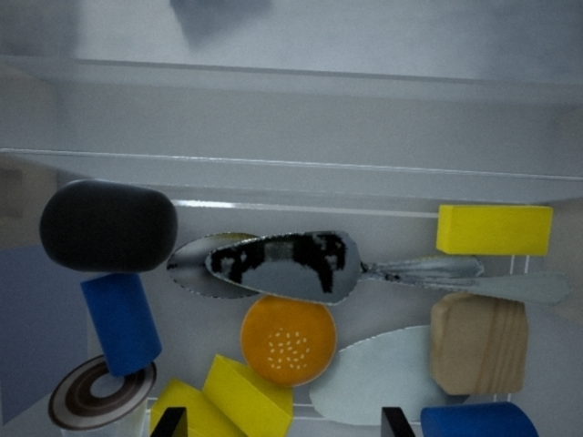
Say the move that gets the fingers lined up with the yellow block located at (492, 229).
Answer: 4.8 inches to the right / 2.8 inches up.
Determine whether the gripper is lined up with the toy bun to a tolerance of 1 inch. (yes/no)
Answer: Yes.
What's the left-right separation from the fingertips to the blue cylinder located at (122, 321)?
Answer: 3.6 inches to the left.
